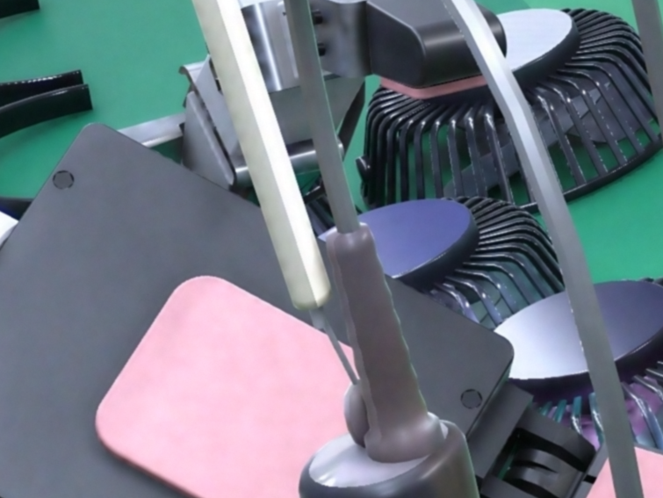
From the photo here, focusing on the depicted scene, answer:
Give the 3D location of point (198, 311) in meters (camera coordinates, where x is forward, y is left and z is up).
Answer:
(1.115, 0.035, -0.016)

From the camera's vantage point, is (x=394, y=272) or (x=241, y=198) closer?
(x=241, y=198)

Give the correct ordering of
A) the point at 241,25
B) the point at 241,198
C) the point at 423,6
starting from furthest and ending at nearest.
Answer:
the point at 241,198
the point at 423,6
the point at 241,25

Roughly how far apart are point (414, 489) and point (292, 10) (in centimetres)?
9.9

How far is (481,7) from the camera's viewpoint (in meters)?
1.055

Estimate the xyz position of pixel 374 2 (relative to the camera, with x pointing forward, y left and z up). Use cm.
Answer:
(105.9, -1.1, 6.1)

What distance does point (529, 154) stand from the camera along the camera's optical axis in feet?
2.291

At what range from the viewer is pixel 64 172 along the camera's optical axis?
113.4cm

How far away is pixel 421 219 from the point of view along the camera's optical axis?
5.509 feet

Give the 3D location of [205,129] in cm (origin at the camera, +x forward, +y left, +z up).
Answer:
(115.1, 3.4, 3.2)

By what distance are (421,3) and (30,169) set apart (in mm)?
980

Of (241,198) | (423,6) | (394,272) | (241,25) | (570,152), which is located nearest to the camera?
(241,25)

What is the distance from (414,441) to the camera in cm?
84.2

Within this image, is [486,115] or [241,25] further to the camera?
[486,115]

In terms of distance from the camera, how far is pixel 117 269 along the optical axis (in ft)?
3.684

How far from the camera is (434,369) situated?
3.662ft

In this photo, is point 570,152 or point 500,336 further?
point 570,152

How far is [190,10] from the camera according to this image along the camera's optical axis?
7.083 feet

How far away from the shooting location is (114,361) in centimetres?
111.1

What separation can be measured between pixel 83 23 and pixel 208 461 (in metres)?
1.114

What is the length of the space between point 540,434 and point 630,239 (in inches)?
23.81

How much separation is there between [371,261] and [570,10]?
1047 mm

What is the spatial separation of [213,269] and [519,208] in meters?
0.573
